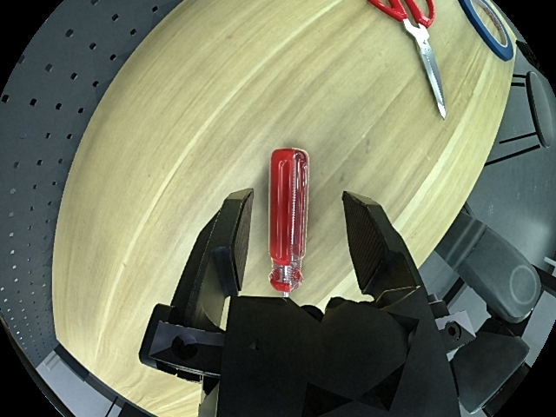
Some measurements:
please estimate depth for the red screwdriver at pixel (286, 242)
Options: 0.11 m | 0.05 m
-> 0.11 m
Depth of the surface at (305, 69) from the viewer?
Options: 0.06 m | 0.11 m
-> 0.11 m
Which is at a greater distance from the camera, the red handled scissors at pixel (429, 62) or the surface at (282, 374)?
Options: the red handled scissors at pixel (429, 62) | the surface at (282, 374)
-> the red handled scissors at pixel (429, 62)
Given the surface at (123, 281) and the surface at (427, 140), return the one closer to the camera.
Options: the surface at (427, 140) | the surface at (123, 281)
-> the surface at (427, 140)
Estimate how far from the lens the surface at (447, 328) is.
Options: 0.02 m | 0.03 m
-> 0.03 m
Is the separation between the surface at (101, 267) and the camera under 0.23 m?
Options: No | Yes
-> Yes
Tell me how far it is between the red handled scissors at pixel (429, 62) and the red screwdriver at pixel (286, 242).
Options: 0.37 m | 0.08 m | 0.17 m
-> 0.17 m
